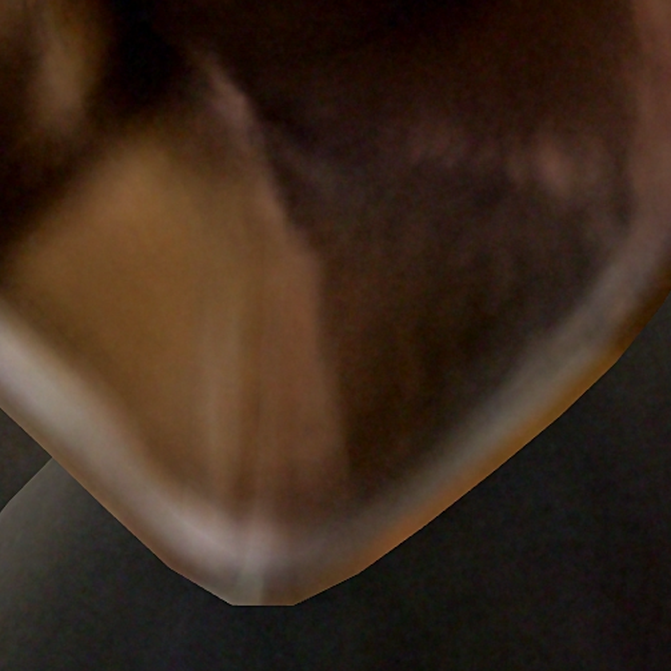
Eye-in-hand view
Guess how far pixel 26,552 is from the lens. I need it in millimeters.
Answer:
188 mm
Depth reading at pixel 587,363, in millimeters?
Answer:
84 mm
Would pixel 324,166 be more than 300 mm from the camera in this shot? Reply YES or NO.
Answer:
NO
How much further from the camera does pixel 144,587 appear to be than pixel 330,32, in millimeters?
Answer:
35 mm
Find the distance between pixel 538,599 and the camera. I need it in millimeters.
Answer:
124 mm
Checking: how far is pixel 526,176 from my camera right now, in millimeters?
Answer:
92 mm
